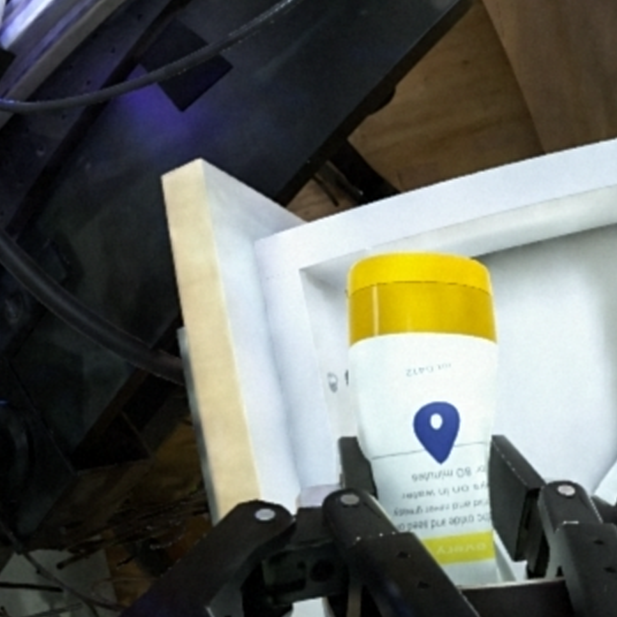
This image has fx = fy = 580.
What planar nudge makes the fingers point straight at the cord seen at x=280, y=9? Use cm. Roughly is fine. Count left and down as positive. Answer: 5, -17
Find the distance between the cord seen at x=280, y=9 and the camera. Use cm. Roughly is fine. Answer: 22
